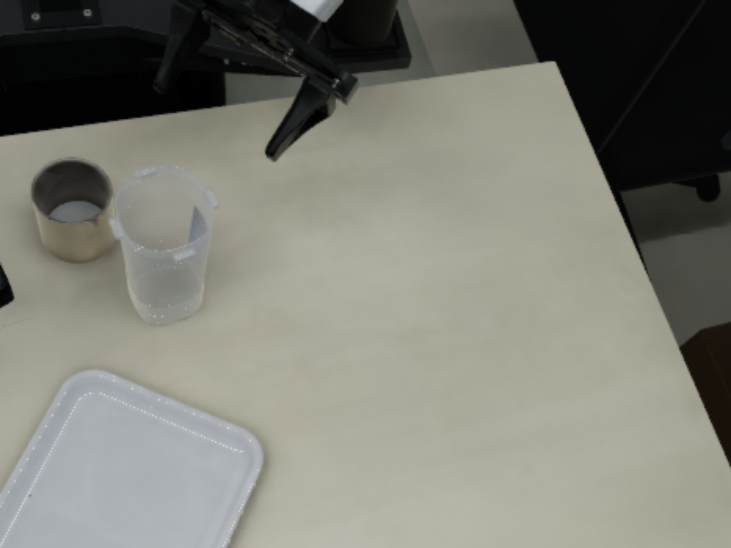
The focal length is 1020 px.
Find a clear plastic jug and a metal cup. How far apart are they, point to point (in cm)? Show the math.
Clear plastic jug: at (179, 211), depth ≈ 92.4 cm
Metal cup: at (63, 197), depth ≈ 98.6 cm
Difference in the image plane ≈ 13.0 cm
Depth difference = 98.6 - 92.4 = 6.2 cm
Distance = sqrt(difference in the image plane^2 + depth difference^2) = sqrt(13.0^2 + 6.2^2) = 14.4 cm
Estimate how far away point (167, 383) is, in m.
0.96
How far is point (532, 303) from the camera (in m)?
1.09
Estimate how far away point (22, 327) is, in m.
0.94
